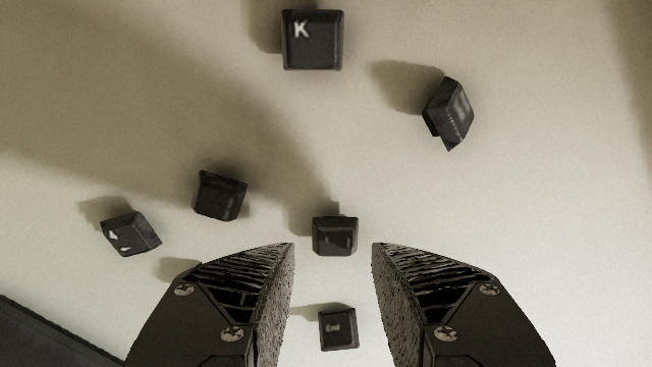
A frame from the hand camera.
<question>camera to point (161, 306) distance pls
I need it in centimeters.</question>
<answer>10.0 centimeters.</answer>
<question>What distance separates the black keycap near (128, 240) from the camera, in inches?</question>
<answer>6.4 inches.</answer>
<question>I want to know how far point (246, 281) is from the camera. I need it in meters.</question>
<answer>0.114 meters.</answer>
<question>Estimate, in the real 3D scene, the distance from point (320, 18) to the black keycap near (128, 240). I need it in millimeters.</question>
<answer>109 millimeters.</answer>
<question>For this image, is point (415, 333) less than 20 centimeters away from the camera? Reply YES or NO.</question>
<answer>YES.</answer>
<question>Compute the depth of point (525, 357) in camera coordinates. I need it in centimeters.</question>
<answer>8.2 centimeters.</answer>
